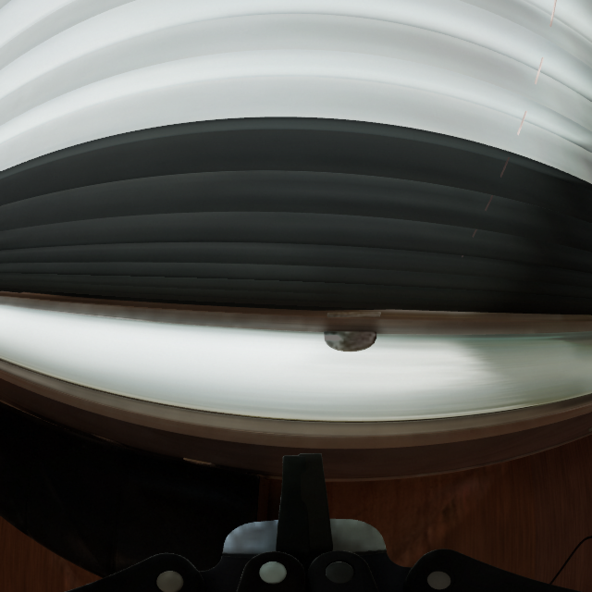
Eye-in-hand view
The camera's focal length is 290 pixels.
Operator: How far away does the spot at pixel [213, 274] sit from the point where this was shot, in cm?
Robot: 15 cm
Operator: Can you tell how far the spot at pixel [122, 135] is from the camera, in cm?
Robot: 9 cm
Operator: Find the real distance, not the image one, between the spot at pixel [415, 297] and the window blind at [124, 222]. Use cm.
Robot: 17 cm
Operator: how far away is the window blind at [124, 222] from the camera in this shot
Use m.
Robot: 0.14 m
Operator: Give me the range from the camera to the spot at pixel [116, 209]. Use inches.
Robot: 5 in
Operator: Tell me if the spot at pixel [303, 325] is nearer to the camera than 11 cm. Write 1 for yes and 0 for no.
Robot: 0
